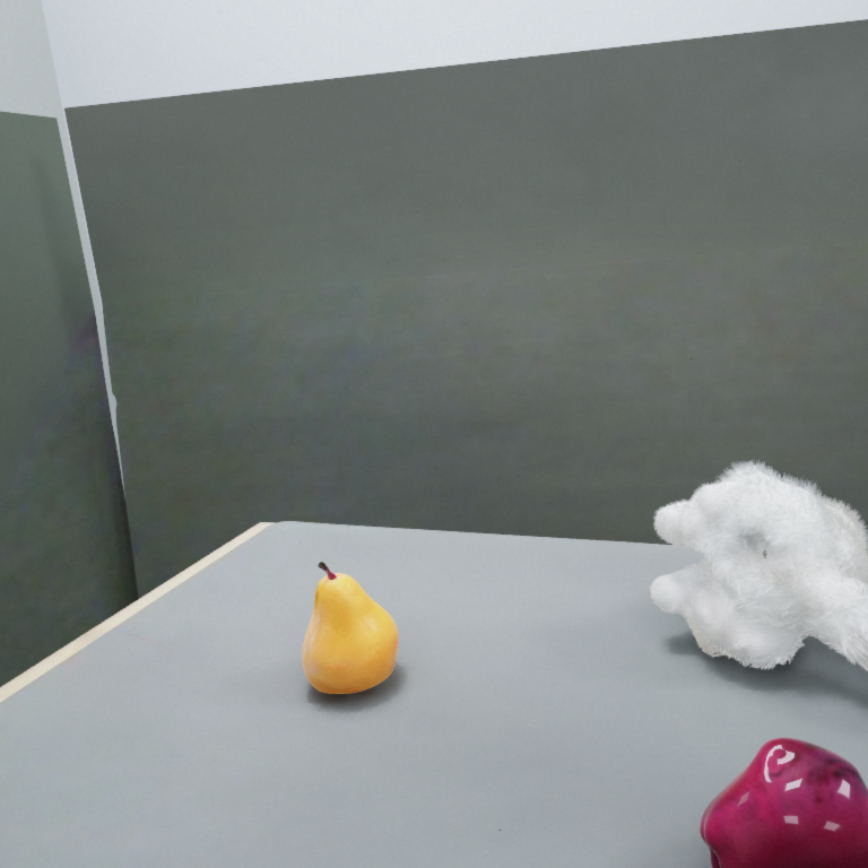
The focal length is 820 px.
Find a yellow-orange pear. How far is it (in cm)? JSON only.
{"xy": [353, 638], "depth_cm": 58.5}
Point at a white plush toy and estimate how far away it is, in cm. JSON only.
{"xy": [761, 587], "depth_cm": 56.8}
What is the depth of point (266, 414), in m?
1.097
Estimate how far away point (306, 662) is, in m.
0.595
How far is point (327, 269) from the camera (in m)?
1.021
